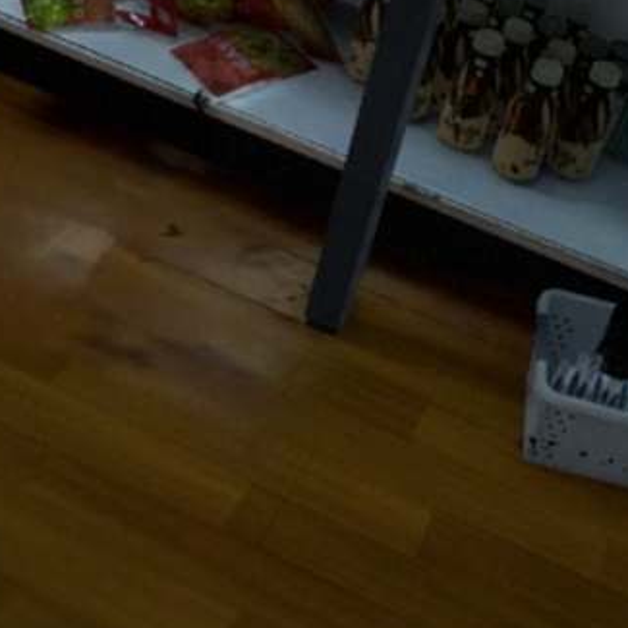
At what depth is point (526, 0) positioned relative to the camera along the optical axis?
1247 mm

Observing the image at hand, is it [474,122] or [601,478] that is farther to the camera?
[474,122]

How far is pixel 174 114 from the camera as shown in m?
1.34

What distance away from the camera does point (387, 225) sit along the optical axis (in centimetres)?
129.8

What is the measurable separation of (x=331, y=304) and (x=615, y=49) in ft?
1.72

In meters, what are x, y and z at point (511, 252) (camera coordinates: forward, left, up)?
(1.241, -0.245, 0.075)

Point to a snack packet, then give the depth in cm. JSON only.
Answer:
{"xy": [62, 2], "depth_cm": 126.9}

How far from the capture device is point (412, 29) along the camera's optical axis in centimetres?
88.5

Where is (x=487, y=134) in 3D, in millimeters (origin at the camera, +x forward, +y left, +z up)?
(1249, -219, 227)

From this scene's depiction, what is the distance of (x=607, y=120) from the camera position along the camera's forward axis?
3.787ft

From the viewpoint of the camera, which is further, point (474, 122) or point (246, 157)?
point (246, 157)

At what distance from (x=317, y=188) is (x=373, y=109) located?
1.177 ft

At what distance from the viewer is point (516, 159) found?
1168 millimetres

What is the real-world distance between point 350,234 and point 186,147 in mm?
388

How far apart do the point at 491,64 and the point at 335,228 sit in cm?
28.2

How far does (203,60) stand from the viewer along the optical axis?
4.095ft

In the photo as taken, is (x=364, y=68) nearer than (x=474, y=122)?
No

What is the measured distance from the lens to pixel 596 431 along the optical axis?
1027 millimetres
